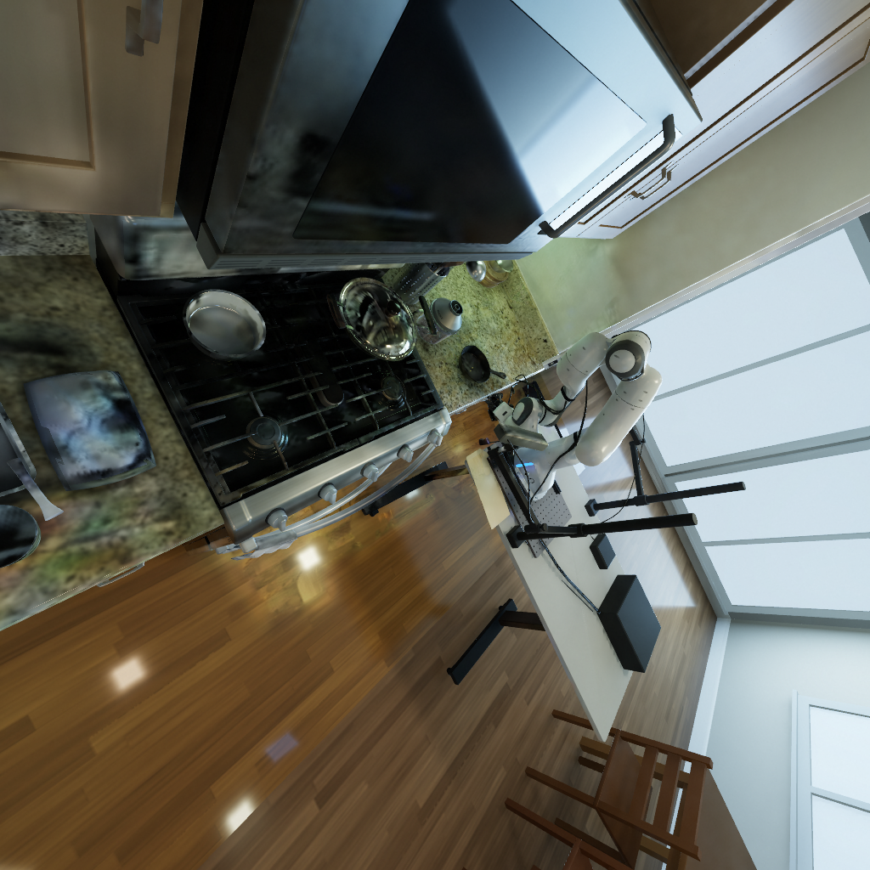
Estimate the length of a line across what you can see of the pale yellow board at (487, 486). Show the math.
Real size ≈ 28.3 cm
Edge pixels: (475, 451), (500, 522)
Apparent size = √((500 - 475)² + (522 - 451)²) = 75 px
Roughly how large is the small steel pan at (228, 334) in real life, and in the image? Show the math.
Real size ≈ 17.4 cm
Edge pixels: (206, 289), (241, 358)
Apparent size = √((241 - 206)² + (358 - 289)²) = 77 px
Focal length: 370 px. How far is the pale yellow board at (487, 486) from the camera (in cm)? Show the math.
Distance from the camera = focal length × real size / apparent size = 370 × 28.3 / 75 = 139.6 cm
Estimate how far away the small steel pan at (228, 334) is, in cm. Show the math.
Distance from the camera = focal length × real size / apparent size = 370 × 17.4 / 77 = 83.6 cm
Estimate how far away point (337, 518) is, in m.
1.069
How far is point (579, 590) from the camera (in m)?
1.544
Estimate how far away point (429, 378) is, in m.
1.312
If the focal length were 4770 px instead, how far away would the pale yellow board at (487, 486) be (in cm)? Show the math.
Distance from the camera = focal length × real size / apparent size = 4770 × 28.3 / 75 = 1799.9 cm
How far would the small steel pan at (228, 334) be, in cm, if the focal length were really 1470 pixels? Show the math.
Distance from the camera = focal length × real size / apparent size = 1470 × 17.4 / 77 = 332.2 cm
